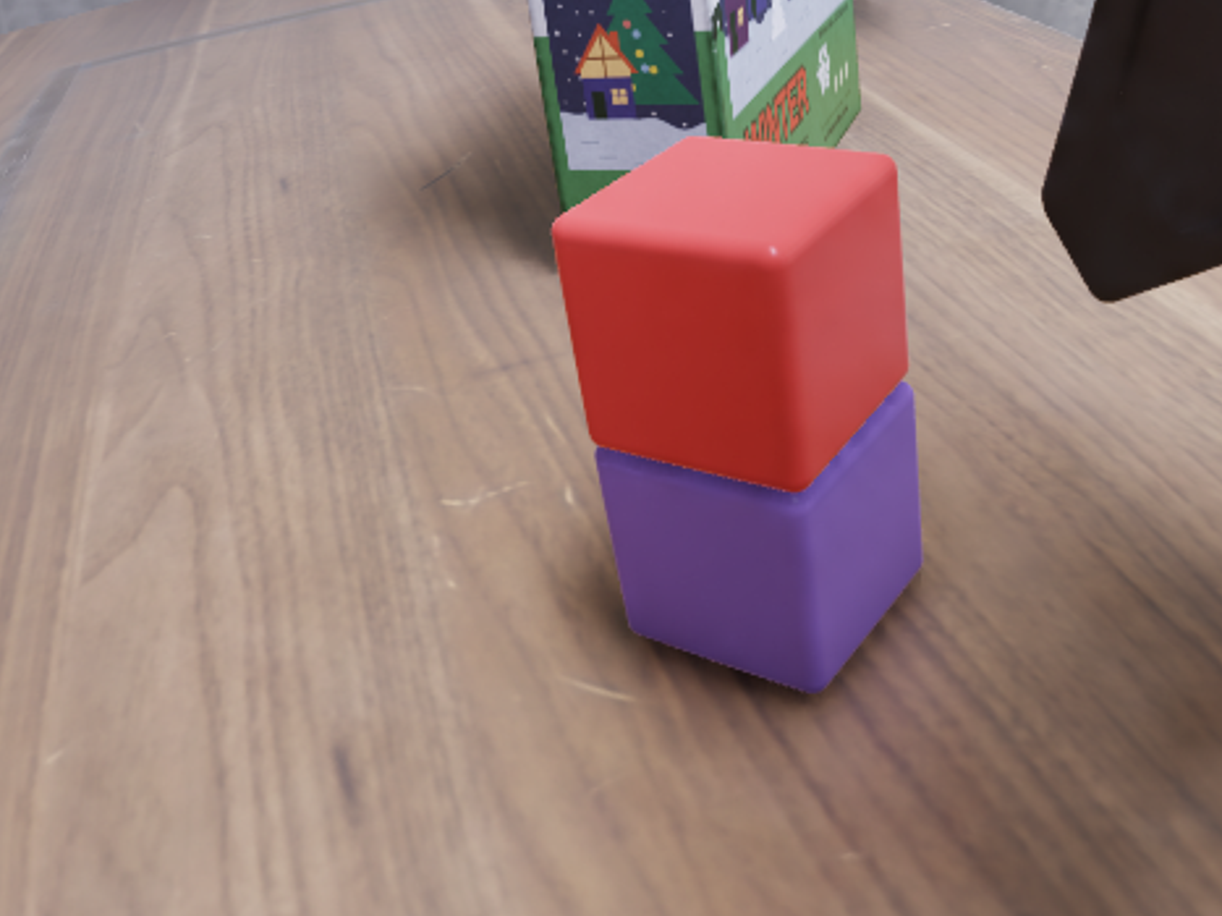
A gripper closing on the red block located at column 686, row 299 needs an opening of about fifty-five millimetres.
The distance separating the purple block located at column 694, row 592 and the red block located at column 686, row 299 is roughly fifty-seven millimetres.
The red block located at column 686, row 299 lies at roughly one hundred ninety-three millimetres from the camera.
